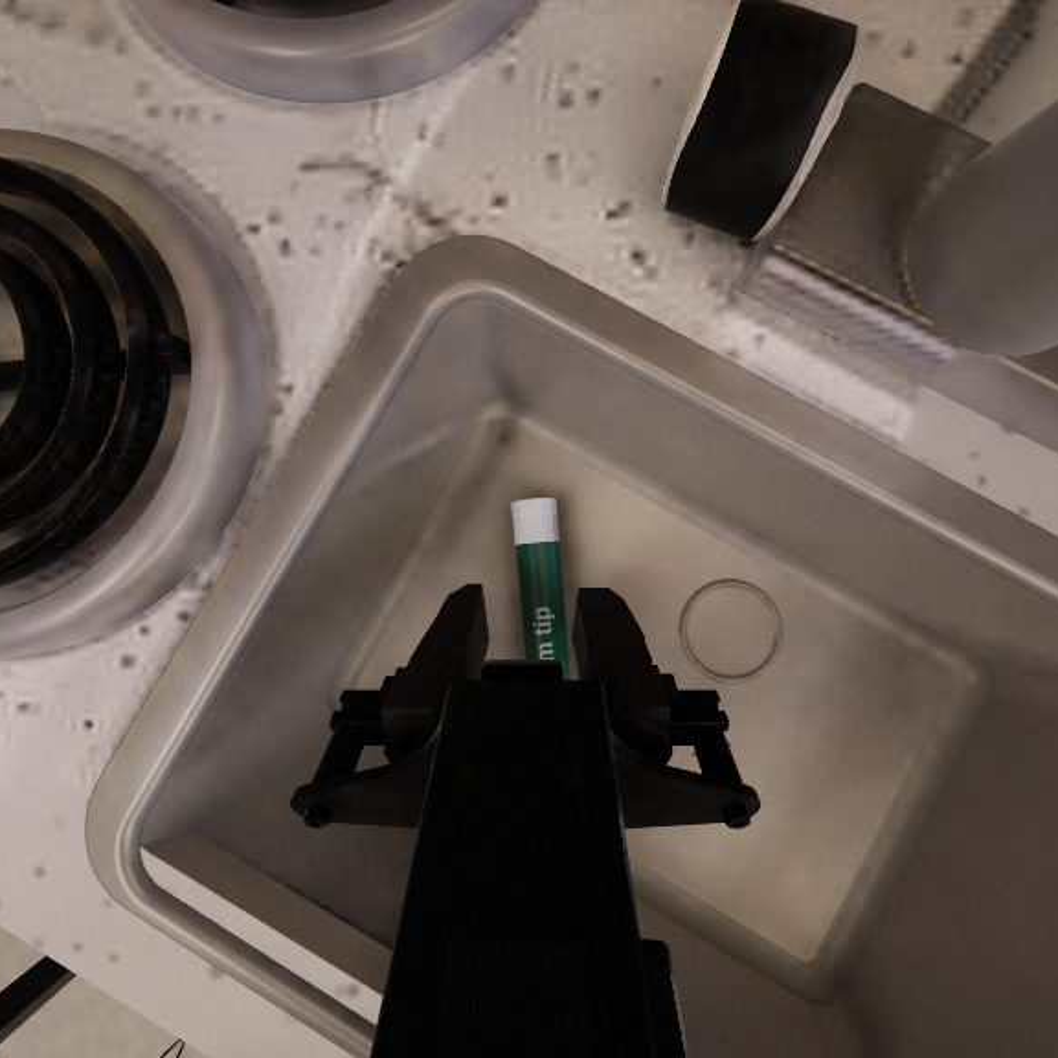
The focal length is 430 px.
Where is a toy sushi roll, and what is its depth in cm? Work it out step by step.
Pixel: (744, 103)
Edge pixels: (694, 93), (824, 141)
Span in pixels = √((824 − 694)² + (141 − 93)²) = 139 px
Real span ≈ 2.6 cm
Depth = focal length × real span / span in pixels = 430 × 2.6 / 139 = 8.0 cm
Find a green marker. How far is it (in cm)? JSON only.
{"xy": [544, 548], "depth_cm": 15.9}
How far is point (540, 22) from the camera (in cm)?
11.9
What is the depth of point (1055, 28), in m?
0.116
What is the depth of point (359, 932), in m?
0.115
